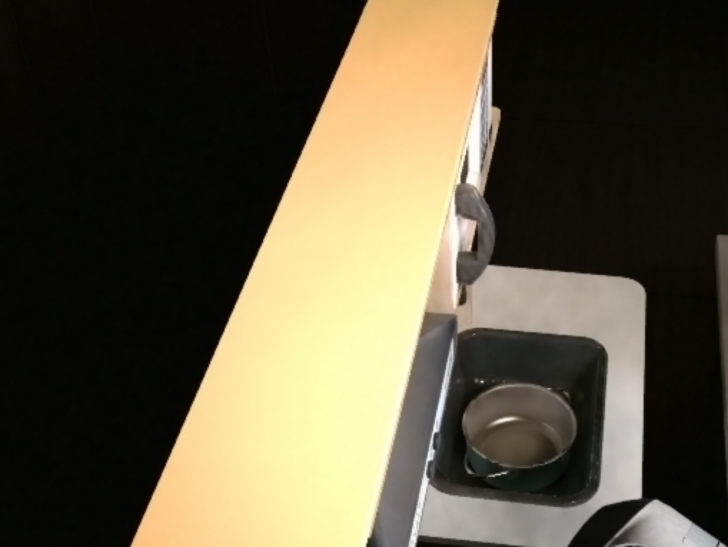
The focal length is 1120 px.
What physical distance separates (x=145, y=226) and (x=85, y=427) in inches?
18.30

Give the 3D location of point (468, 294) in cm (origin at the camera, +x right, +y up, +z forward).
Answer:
(11.8, -2.3, 126.8)

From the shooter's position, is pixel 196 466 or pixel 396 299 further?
pixel 396 299

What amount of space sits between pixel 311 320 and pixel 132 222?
5.141 ft

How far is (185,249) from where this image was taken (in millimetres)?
2342

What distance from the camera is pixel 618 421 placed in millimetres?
1170

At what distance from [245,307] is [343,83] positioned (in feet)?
0.938

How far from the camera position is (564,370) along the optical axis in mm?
1277

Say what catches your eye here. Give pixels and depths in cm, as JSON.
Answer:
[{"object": "pot", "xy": [531, 450], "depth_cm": 122.4}]

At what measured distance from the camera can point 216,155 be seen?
252.5 centimetres

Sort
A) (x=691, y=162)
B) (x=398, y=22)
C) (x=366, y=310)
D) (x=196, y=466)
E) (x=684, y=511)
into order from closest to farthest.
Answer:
(x=196, y=466) < (x=366, y=310) < (x=398, y=22) < (x=684, y=511) < (x=691, y=162)

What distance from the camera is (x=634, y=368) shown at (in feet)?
4.026

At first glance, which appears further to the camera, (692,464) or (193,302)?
(193,302)

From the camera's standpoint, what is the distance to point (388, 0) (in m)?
1.066

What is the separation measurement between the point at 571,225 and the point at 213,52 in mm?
826

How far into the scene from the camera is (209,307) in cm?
219.9

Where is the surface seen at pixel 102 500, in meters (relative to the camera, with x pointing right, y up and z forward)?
(-0.425, -0.369, 1.849)

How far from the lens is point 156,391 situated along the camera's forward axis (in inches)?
79.99
